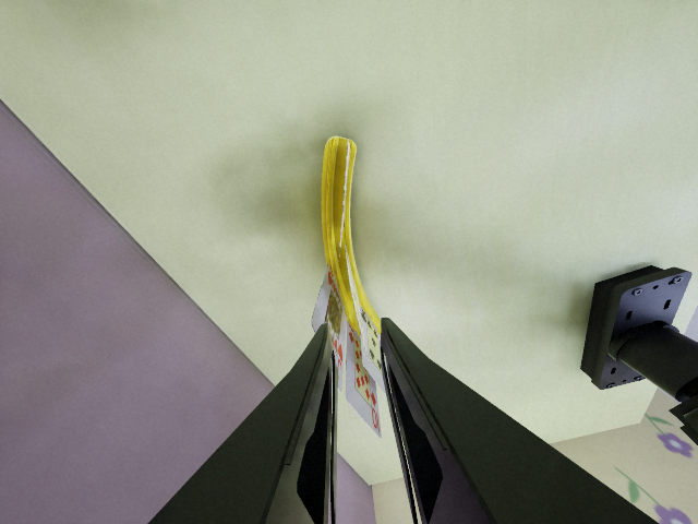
depth of the point at column 315, row 50	0.149 meters
the point at column 122, row 162 observed depth	0.175 meters
far object the point at column 192, row 299 vs the point at column 424, row 194	the point at column 192, row 299
the point at column 653, row 218 z distance from camera	0.221 meters
distance between the point at column 122, row 162 and the point at column 650, row 167	0.483 meters
